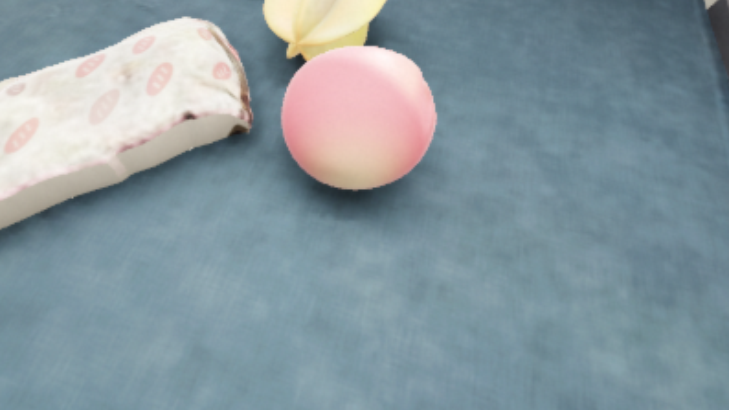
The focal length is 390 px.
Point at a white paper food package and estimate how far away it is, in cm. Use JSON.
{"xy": [151, 107], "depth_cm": 18.9}
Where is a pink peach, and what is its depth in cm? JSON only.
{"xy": [342, 144], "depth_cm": 15.9}
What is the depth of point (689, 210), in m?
0.21
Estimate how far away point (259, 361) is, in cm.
16.2
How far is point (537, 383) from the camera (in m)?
0.16
